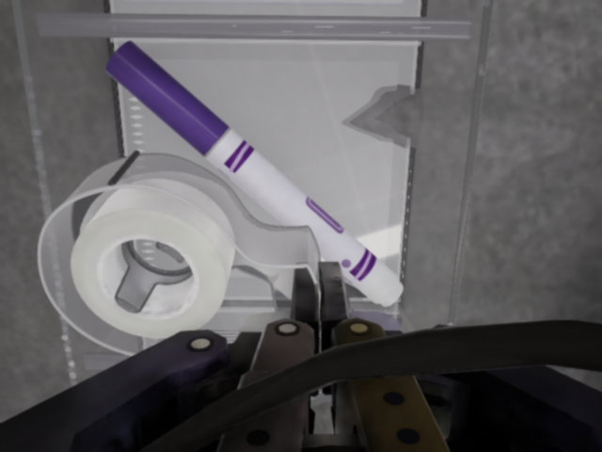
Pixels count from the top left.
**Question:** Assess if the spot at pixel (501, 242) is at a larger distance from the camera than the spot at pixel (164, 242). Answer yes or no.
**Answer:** yes

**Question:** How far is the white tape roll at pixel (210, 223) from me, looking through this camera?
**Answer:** 0.146 metres

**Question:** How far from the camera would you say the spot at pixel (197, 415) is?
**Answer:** 0.075 metres

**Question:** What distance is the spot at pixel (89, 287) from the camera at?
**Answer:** 0.147 metres

